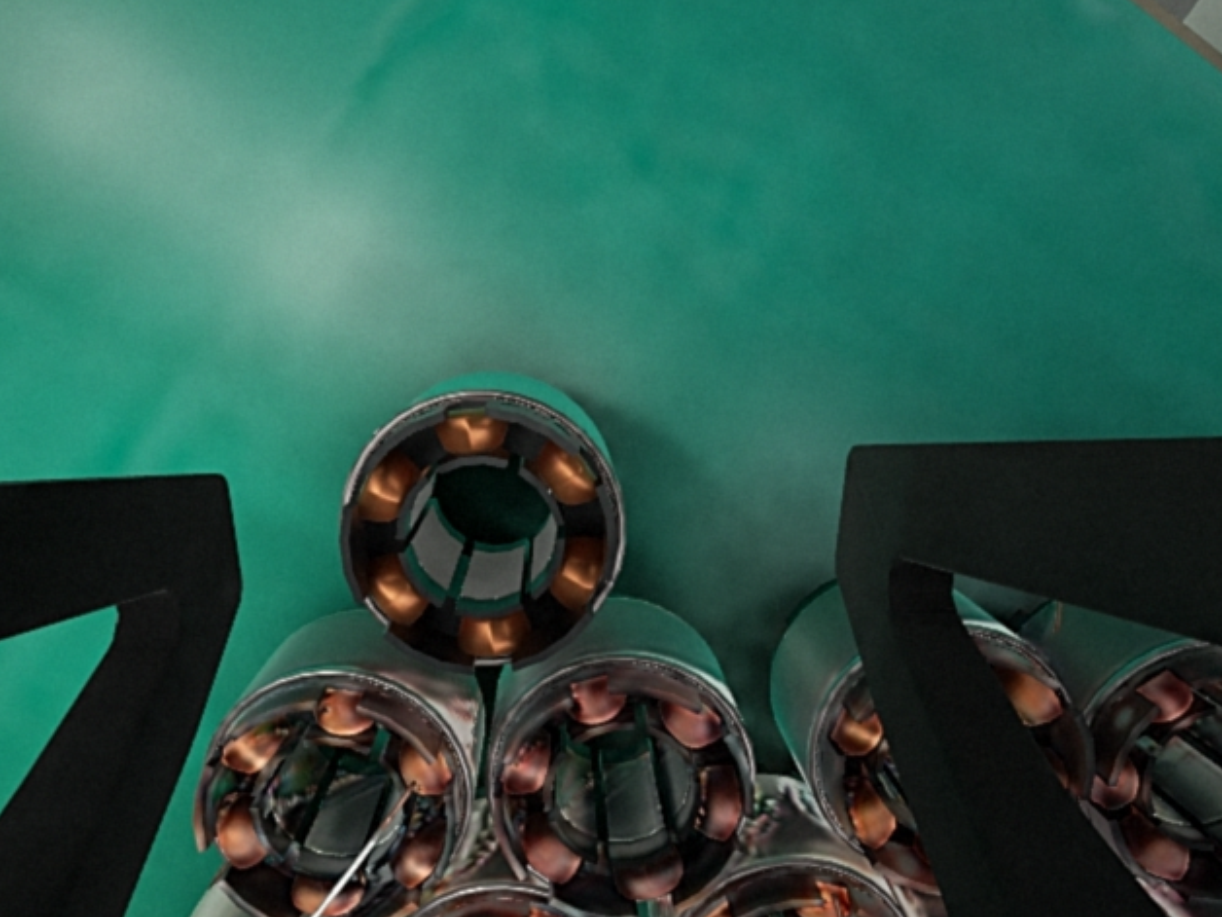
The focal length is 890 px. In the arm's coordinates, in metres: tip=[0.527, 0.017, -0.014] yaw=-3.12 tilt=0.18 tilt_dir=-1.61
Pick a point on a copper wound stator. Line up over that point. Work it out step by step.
Copper wound stator: at (555, 448)
Going straight down, the gripper lands at: (542, 443)
Gap right in the picture ~ 0.002 m
Gap up in the picture ~ 0.000 m
Picture right, in the arm's axes = (cos(yaw), sin(yaw)) = (cos(-3.12), sin(-3.12)) = (-1.000, -0.022)
Picture up, in the arm's axes = (-sin(yaw), cos(yaw)) = (0.022, -1.000)
Move = gap right * picture right + gap up * picture up = 0.002 * (-1.000, -0.022) + 0.000 * (0.022, -1.000) = (-0.002, 0.000) m
Goal = tip + move = (0.527, 0.017) + (-0.002, 0.000) = (0.525, 0.017) m
Distance to move = sqrt((-0.002)**2 + 0.000**2) = 0.002 m
Already lined up (within 0.02 m)? 0.002 < 0.02, so yes
